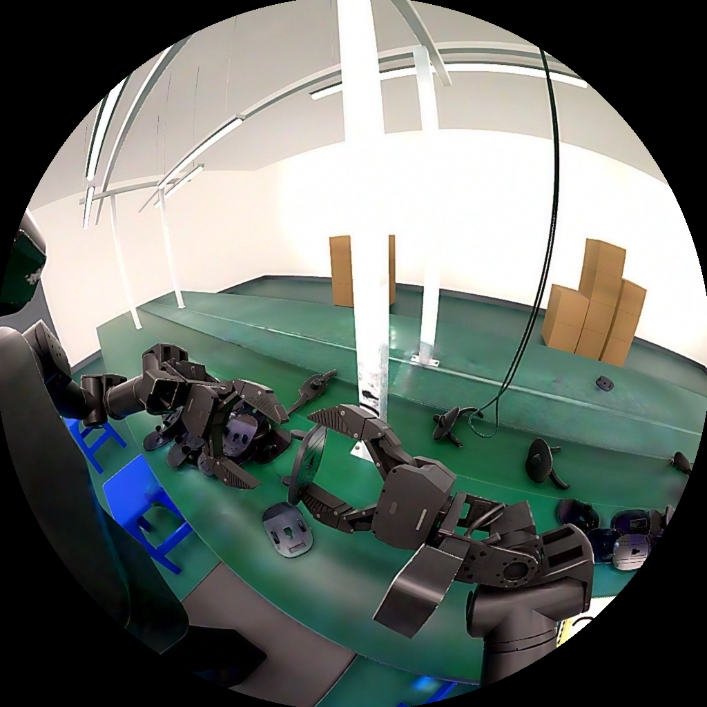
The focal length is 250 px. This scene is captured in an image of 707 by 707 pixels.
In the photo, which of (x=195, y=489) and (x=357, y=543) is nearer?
(x=357, y=543)

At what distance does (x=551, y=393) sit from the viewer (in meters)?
0.670

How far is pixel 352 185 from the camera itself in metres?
0.276

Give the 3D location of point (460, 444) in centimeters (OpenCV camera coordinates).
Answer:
(26.6, 22.7, 54.4)

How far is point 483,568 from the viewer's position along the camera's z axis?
0.373 feet

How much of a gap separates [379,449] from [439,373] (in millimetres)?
663

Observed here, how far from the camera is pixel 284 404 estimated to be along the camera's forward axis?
73.8 centimetres

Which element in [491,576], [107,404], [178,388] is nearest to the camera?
[491,576]

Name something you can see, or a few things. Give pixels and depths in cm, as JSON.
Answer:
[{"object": "white post", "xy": [368, 324], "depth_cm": 37.0}, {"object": "black pronged oval plate", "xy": [537, 462], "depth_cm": 41.7}]

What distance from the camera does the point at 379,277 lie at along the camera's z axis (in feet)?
1.074

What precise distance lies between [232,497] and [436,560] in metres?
0.513

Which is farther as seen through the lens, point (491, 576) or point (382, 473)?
point (382, 473)

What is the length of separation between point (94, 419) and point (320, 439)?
0.564m

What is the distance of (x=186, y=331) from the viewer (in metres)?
1.349

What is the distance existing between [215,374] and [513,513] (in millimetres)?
1014

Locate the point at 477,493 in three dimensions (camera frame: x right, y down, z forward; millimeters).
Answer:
(269, 304, 430)

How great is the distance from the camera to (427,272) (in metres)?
0.733

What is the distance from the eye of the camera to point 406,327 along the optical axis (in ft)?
3.880
